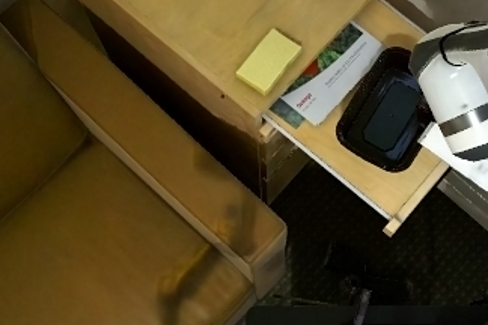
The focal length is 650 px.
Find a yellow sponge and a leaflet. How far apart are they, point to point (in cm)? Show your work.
Yellow sponge: pixel (279, 57), depth ≈ 118.3 cm
Leaflet: pixel (292, 118), depth ≈ 122.0 cm
Offset across the image ≈ 10.8 cm
Depth offset = 122.0 − 118.3 = 3.7 cm
Distance = √(offset across the image² + depth offset²) = √(10.8² + 3.7²) = 11.4 cm
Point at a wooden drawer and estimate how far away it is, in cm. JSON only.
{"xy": [267, 169], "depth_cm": 145.8}
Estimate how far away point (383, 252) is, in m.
1.878
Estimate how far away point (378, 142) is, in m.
1.162
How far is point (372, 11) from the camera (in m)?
1.279
